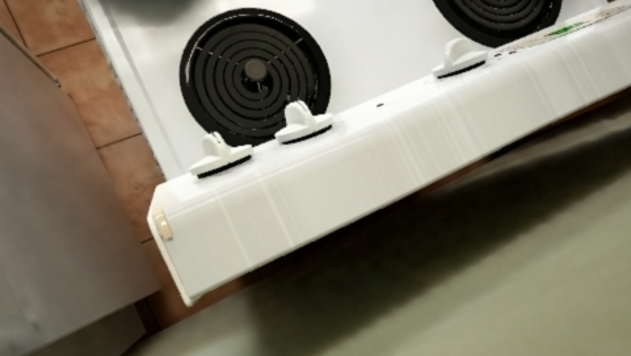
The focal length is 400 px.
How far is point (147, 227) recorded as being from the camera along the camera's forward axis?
1304 millimetres

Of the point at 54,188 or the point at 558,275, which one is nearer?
the point at 558,275

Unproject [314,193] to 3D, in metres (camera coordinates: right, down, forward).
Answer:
(-0.001, 0.011, 0.254)

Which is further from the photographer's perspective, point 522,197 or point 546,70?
point 522,197

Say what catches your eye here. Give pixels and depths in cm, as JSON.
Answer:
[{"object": "stove knob", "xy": [322, 124], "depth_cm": 30.6}]

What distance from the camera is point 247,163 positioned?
29.2 cm

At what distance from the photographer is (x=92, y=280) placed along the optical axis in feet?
2.404

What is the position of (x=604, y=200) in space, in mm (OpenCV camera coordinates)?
(269, 21, 360)

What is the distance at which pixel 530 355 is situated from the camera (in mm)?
179

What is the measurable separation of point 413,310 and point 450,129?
0.484 feet

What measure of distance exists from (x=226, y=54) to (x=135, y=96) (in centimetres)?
12.1

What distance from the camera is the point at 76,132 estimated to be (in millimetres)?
1160

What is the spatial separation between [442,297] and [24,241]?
57.0 cm

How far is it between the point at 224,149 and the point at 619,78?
32.4 centimetres

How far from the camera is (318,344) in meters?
0.348

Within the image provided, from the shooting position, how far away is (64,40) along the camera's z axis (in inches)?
53.99

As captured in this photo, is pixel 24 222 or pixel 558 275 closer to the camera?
pixel 558 275

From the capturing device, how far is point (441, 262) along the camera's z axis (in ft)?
1.389
